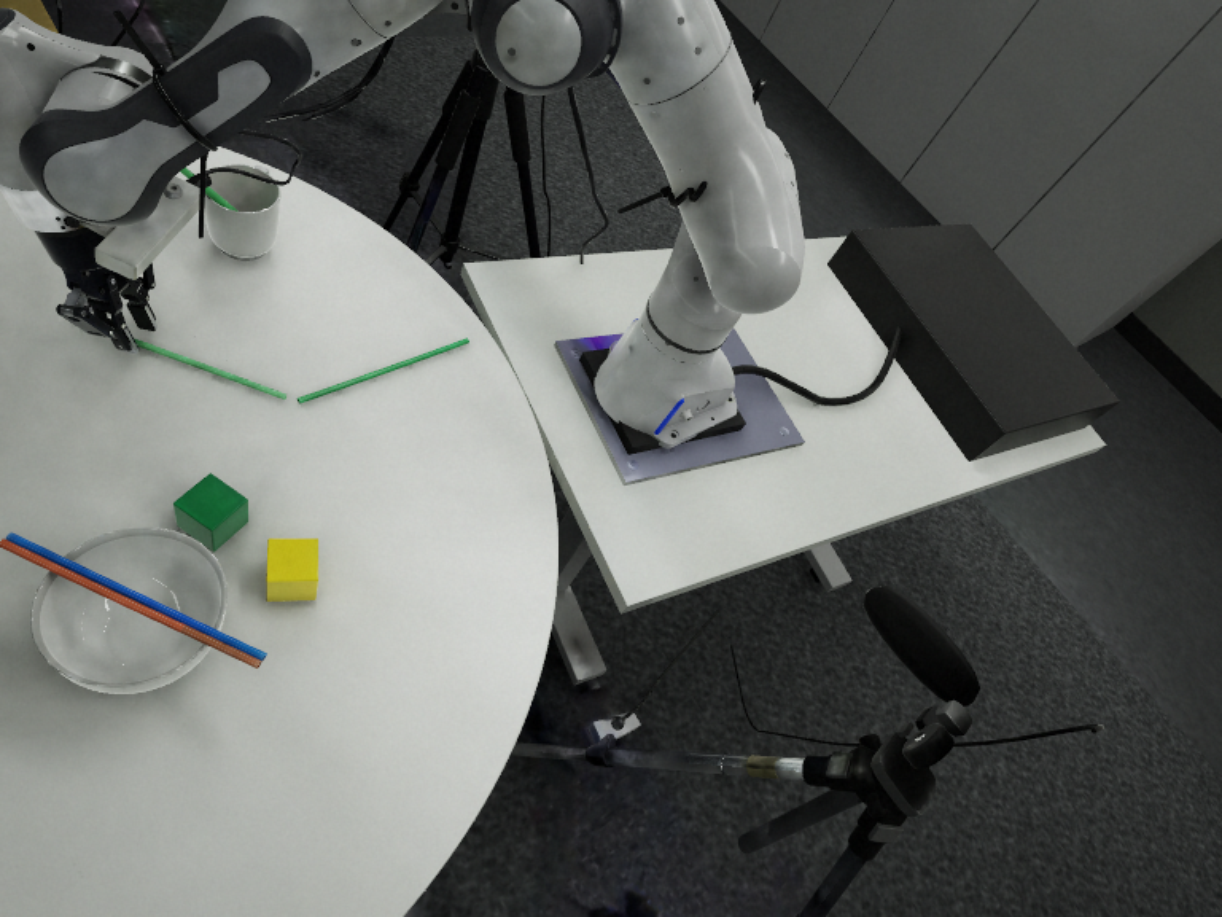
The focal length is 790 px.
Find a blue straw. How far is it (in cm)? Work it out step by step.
Pixel: (153, 604)
Edges: (6, 535), (265, 657)
Size in pixels = √((265 − 6)² + (657 − 535)²) = 286 px
Physical size ≈ 24.8 cm
Distance = focal length × physical size / size in pixels = 790 × 24.8 / 286 = 68.5 cm
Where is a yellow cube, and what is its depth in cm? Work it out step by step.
Pixel: (295, 577)
Edges: (291, 538), (291, 600)
Size in pixels = 600 − 538 = 62 px
Physical size ≈ 6.6 cm
Distance = focal length × physical size / size in pixels = 790 × 6.6 / 62 = 84.1 cm
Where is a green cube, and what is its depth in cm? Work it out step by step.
Pixel: (209, 516)
Edges: (191, 487), (233, 535)
Size in pixels = √((233 − 191)² + (535 − 487)²) = 64 px
Physical size ≈ 6.7 cm
Distance = focal length × physical size / size in pixels = 790 × 6.7 / 64 = 82.7 cm
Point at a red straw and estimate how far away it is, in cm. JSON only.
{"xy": [250, 659], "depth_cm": 70.7}
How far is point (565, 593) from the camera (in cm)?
168.3
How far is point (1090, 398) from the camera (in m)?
1.43
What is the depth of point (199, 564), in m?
0.77
